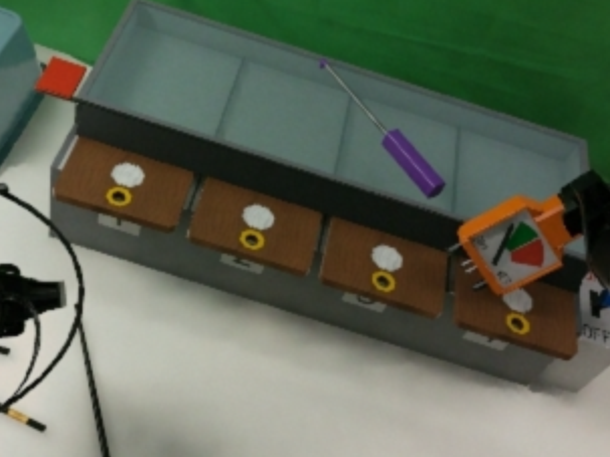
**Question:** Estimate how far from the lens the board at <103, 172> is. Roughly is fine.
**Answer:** 73 centimetres

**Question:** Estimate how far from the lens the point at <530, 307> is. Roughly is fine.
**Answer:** 77 centimetres

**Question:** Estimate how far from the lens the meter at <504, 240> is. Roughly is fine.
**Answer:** 71 centimetres

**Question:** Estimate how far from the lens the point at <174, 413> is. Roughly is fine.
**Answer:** 72 centimetres

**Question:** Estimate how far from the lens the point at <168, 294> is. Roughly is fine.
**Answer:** 80 centimetres

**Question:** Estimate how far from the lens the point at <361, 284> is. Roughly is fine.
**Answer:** 73 centimetres

